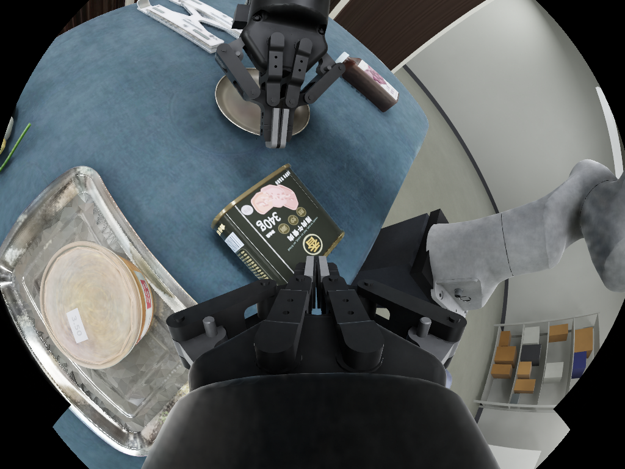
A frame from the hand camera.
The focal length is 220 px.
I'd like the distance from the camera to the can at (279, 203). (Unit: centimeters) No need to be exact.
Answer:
19
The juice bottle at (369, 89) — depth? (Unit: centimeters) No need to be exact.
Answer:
39
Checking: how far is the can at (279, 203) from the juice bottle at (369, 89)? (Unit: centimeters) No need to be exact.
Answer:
37
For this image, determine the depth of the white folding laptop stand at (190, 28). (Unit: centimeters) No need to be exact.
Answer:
22
